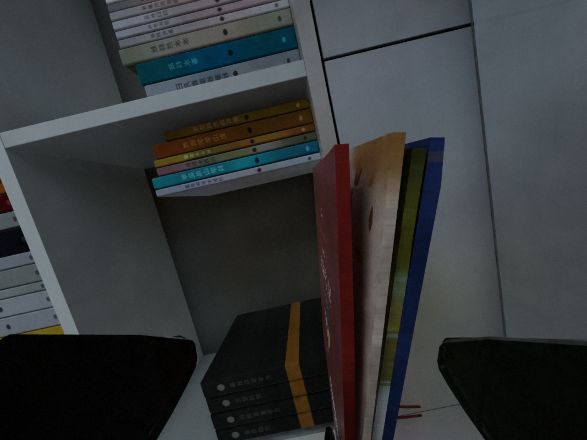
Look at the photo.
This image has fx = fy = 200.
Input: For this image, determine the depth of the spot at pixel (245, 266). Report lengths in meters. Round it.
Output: Somewhere near 0.49 meters.
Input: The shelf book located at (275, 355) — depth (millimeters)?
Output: Somewhere near 301 millimeters.
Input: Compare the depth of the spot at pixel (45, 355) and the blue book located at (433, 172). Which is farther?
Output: I'd go with the blue book located at (433, 172).
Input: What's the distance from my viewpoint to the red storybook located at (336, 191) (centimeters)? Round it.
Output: Maybe 8 centimeters.
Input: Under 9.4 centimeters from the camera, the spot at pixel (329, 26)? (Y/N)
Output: N
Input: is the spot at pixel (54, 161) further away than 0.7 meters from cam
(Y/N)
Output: N
